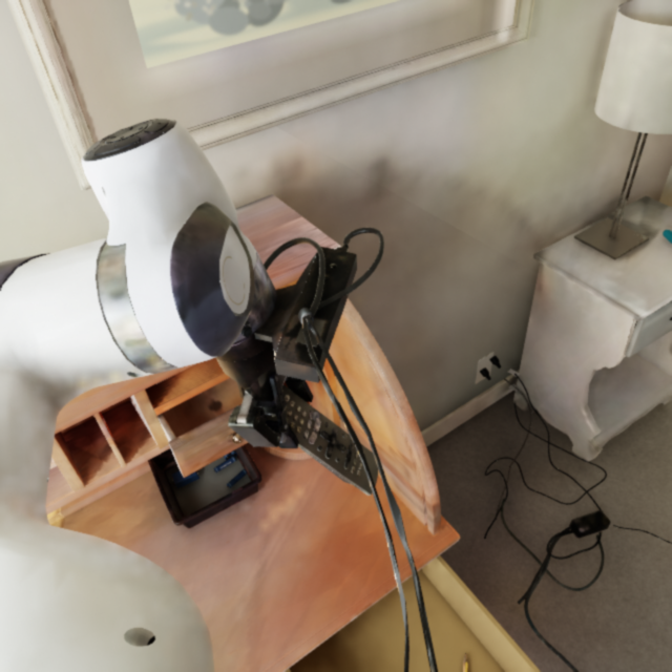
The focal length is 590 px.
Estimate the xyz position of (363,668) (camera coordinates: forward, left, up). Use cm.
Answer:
(104.2, -4.9, -58.3)

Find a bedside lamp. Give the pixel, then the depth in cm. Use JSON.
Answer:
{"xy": [649, 42], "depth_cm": 130.7}

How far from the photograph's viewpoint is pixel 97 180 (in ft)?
1.287

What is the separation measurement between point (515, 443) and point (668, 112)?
1153 millimetres

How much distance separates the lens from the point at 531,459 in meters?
2.038

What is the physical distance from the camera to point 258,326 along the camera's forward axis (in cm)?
50.0

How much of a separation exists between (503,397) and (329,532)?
1357 millimetres

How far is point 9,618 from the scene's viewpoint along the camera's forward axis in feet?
0.716

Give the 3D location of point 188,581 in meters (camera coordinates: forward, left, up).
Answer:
(1.010, 0.251, -0.417)

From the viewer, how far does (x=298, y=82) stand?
1.040m

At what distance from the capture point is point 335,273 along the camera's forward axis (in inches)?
20.56

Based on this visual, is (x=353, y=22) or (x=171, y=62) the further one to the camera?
(x=353, y=22)

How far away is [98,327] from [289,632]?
0.752 m

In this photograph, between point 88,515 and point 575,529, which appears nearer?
point 88,515

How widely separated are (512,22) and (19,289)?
4.015 ft

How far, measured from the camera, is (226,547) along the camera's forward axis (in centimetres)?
105.0

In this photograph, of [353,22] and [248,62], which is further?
[353,22]

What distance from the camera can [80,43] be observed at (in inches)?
32.16
